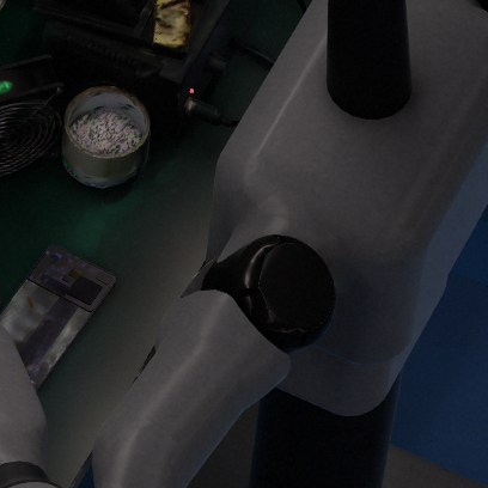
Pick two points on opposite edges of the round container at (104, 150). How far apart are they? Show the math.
True size ≈ 10.0 cm
Endpoints: (103, 190), (108, 86)
Apparent size = sqrt((108 - 103)^2 + (190 - 86)^2) = 104 px
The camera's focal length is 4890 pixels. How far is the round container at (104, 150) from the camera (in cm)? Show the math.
Depth = focal length * true size / apparent size = 4890 * 10.0 / 104 = 470.2 cm
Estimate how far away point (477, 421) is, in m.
5.454
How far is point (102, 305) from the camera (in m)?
4.617
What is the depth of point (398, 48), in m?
4.177
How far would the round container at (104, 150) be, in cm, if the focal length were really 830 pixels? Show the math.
Depth = focal length * true size / apparent size = 830 * 10.0 / 104 = 79.8 cm
